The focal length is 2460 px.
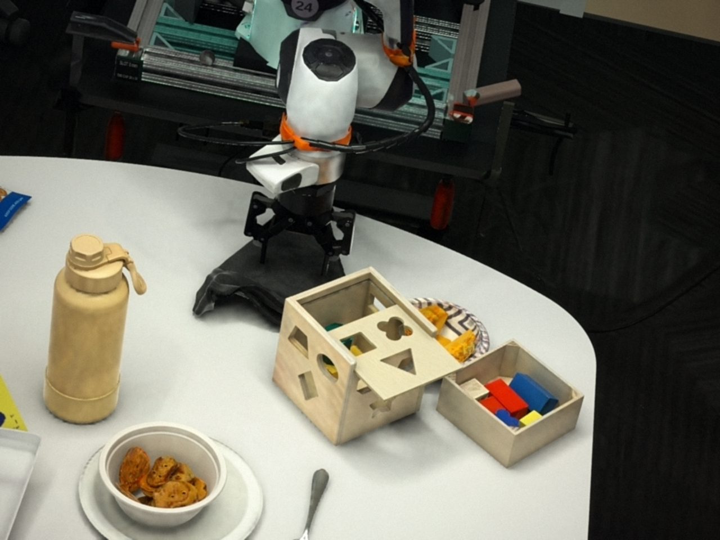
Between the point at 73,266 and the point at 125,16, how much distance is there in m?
0.75

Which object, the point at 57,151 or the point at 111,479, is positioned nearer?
the point at 111,479

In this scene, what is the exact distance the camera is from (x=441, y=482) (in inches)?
120.93

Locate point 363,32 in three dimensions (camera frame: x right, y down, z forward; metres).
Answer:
(0.005, -0.342, 3.532)

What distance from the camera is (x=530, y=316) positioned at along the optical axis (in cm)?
334.3

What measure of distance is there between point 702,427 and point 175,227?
1.33 metres

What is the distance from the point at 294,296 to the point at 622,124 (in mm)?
2048

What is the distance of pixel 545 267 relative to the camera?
15.139 feet

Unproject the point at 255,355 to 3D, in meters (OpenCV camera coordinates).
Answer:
(-0.137, 0.111, 3.201)

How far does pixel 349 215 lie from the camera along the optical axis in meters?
3.24

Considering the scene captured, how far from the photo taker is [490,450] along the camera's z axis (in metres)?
3.12

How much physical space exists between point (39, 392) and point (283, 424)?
12.20 inches

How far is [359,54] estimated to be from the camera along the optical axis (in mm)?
3167

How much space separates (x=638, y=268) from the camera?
465.3cm

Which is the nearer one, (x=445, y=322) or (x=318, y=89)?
(x=318, y=89)

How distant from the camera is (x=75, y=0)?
3666 millimetres

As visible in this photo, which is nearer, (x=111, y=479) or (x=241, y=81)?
(x=111, y=479)
